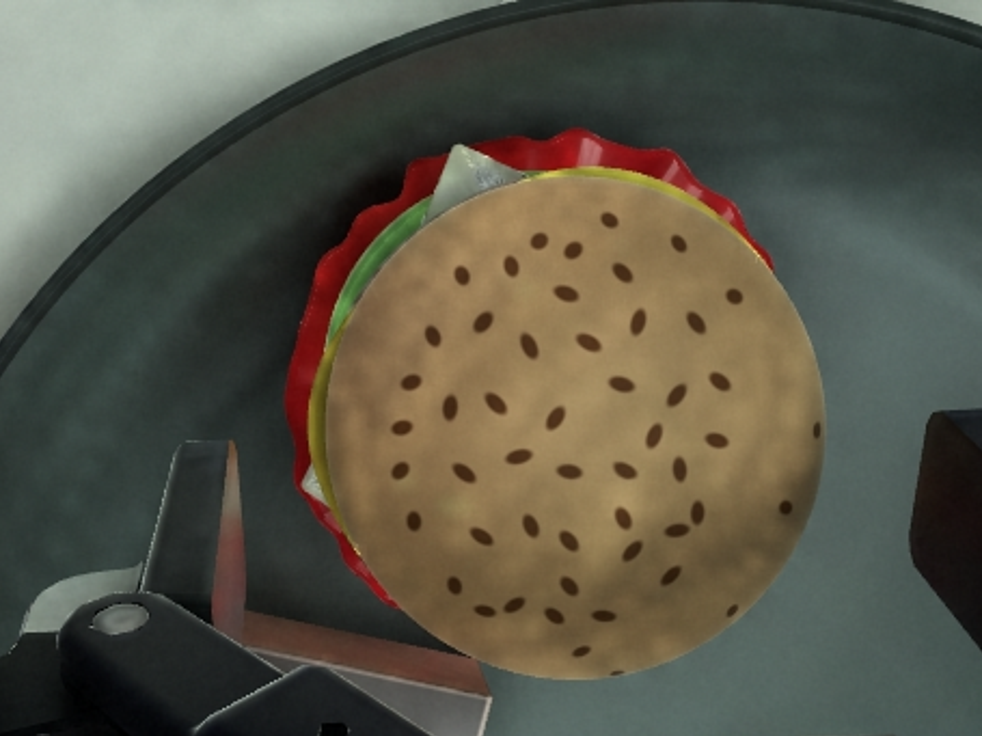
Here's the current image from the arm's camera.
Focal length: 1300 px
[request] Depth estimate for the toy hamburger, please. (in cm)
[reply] 15.3 centimeters or so.
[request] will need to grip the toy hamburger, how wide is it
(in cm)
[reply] 8.2 centimeters, roughly.
